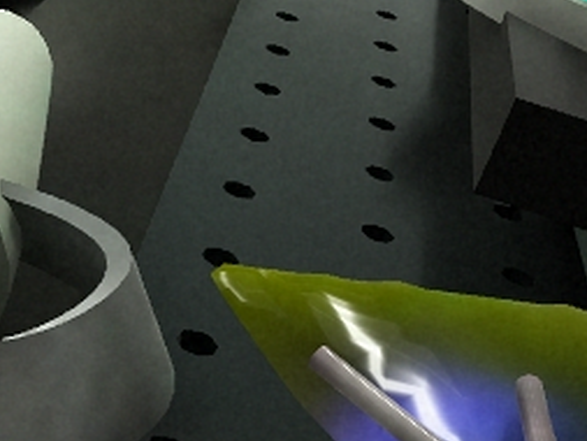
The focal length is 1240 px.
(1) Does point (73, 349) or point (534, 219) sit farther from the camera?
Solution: point (534, 219)
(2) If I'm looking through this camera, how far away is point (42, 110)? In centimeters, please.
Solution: 20.7
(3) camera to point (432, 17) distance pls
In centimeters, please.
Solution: 34.6
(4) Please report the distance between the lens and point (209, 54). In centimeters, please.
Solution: 31.0
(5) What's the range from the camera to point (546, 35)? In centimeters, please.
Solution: 23.0
